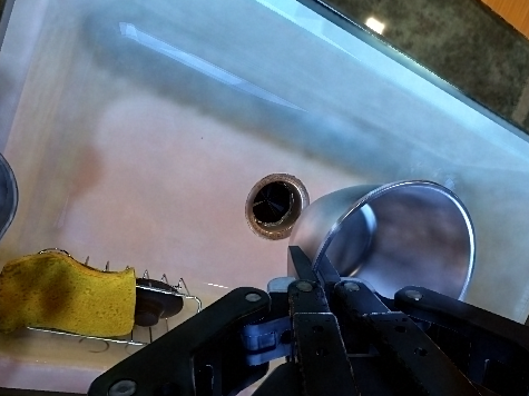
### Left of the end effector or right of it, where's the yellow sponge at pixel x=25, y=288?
left

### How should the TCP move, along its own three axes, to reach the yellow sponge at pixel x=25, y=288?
9.0 inches to the left, 3.7 inches down, 6.5 inches forward

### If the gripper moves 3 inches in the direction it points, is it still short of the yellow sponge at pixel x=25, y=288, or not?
yes

